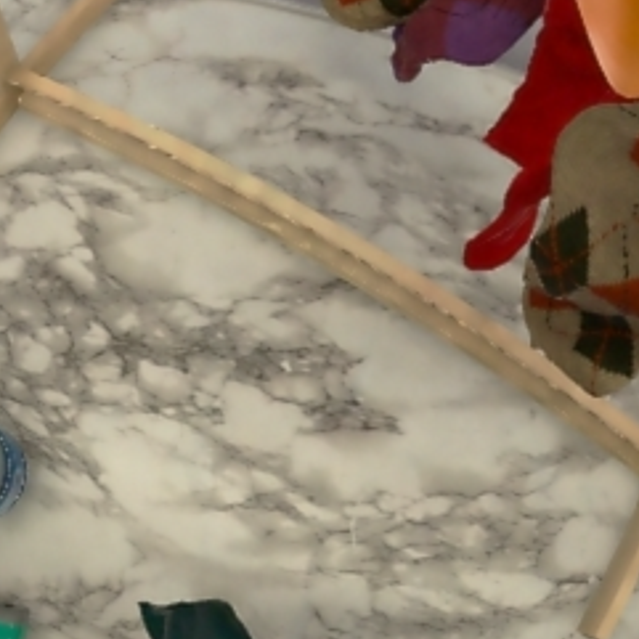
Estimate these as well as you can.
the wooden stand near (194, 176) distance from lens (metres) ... 0.46
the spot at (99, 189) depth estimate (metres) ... 0.46
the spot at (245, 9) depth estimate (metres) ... 0.53
